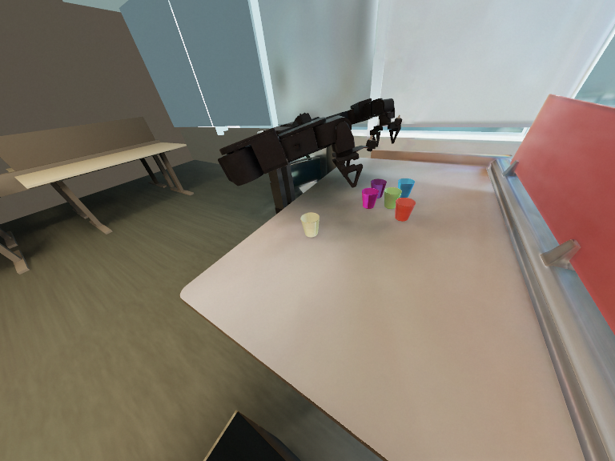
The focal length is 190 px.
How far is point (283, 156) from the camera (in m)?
0.535
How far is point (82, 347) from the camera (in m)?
1.232
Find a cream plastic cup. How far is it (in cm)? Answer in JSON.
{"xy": [313, 220], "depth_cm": 77.9}
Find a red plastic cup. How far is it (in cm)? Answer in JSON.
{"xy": [399, 211], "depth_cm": 76.9}
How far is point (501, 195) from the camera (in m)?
0.885
